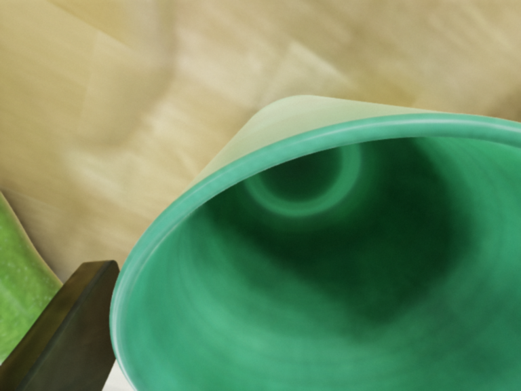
1. Gripper aimed at pixel x=309, y=234, within 5 cm?
(A) No
(B) Yes
(B) Yes
2. whats the distance gripper tips -> pixel x=72, y=207
(A) 6 cm
(B) 11 cm
(B) 11 cm
3. Left of the end effector or right of it, where's pixel x=171, y=149?
(A) left
(B) right
(A) left
4. Pixel x=309, y=234: how far in front of the fingers, along the direction the hand points?
(A) 5 cm
(B) 3 cm
(B) 3 cm
